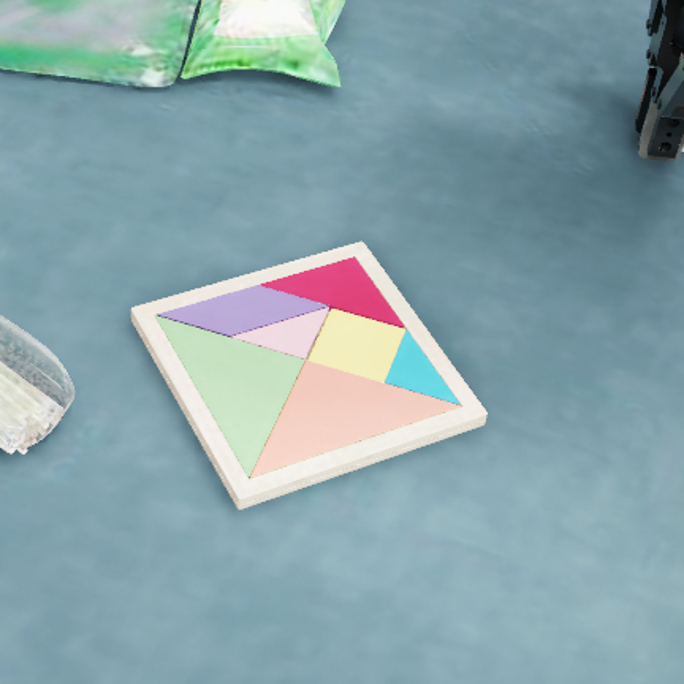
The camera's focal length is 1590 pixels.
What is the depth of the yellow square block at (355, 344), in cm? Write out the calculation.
Real size ≈ 3.5 cm
Edges: (320, 334), (394, 356)
Apparent size = √((394 − 320)² + (356 − 334)²) = 77 px
Distance from the camera = focal length × real size ÷ apparent size = 1590 × 3.5 ÷ 77 = 72.3 cm
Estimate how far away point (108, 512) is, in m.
0.64
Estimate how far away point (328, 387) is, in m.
0.69
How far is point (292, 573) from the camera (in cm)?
63.0
